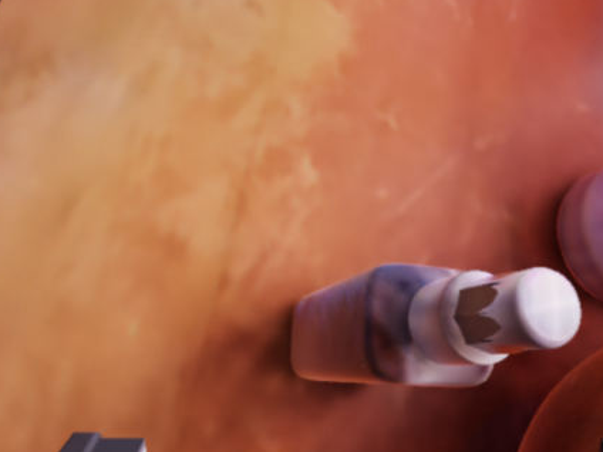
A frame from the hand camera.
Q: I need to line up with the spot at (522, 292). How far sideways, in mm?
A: 35 millimetres to the right
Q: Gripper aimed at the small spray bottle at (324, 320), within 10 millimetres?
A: no
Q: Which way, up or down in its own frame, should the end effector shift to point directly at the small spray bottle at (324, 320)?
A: down
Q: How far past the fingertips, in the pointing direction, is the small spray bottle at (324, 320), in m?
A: 0.088 metres
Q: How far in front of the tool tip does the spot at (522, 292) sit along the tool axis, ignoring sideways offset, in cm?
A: 1.9 centimetres
